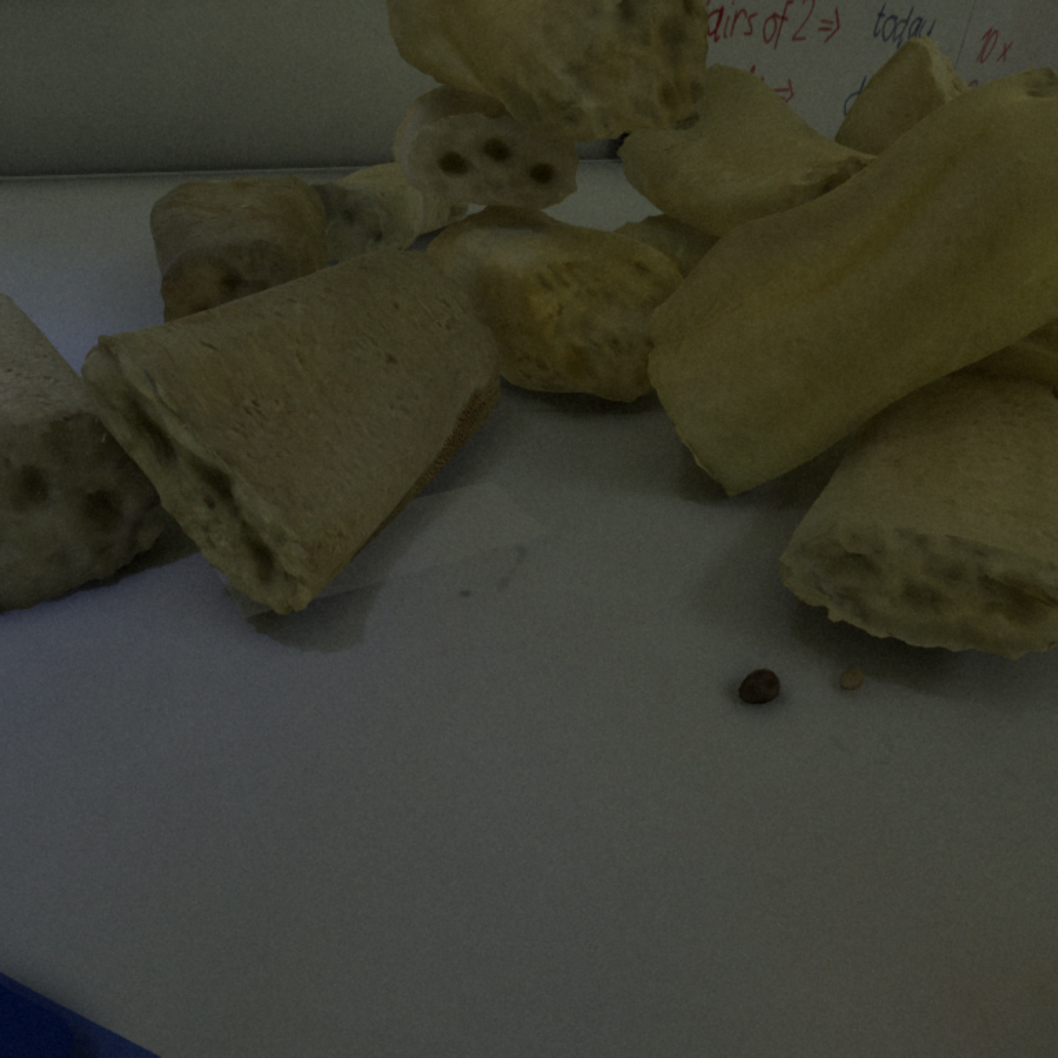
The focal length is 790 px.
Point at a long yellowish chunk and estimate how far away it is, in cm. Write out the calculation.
Location: (758, 351)
Edge pixels: (830, 191), (940, 377)
Size in pixels = √((940 - 830)² + (377 - 191)²) = 216 px
True size ≈ 7.1 cm
Depth = focal length × true size / size in pixels = 790 × 7.1 / 216 = 26.0 cm
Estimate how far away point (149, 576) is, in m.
0.231
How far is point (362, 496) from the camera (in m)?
0.230
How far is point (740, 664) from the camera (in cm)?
22.0
